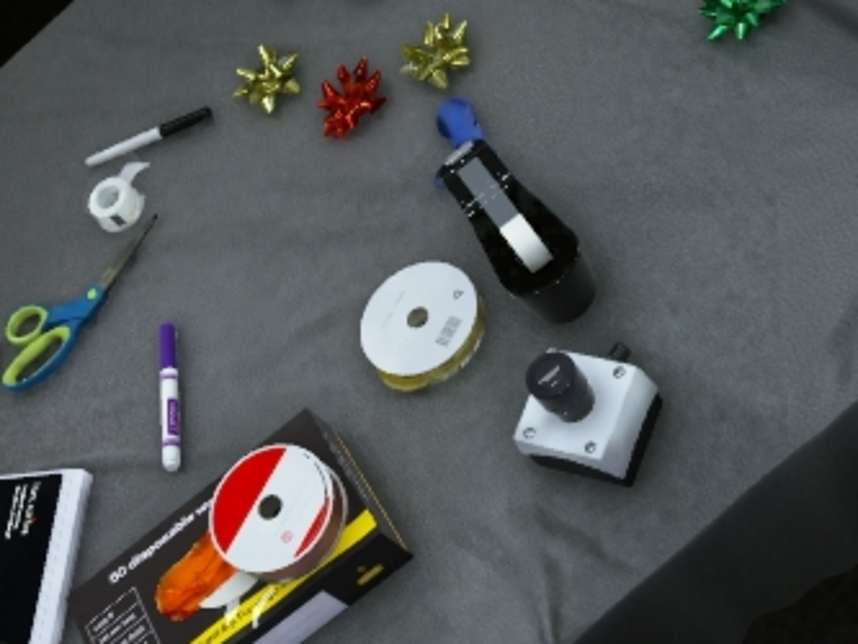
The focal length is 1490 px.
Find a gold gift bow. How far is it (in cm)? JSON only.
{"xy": [439, 60], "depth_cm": 125.8}
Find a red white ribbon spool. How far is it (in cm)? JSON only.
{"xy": [282, 485], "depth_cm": 107.1}
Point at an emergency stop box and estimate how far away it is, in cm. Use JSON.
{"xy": [619, 400], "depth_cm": 101.4}
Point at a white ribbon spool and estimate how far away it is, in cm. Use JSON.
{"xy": [426, 284], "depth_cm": 117.3}
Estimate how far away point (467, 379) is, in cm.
114.4
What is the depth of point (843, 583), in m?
1.69
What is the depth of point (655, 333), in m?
1.09
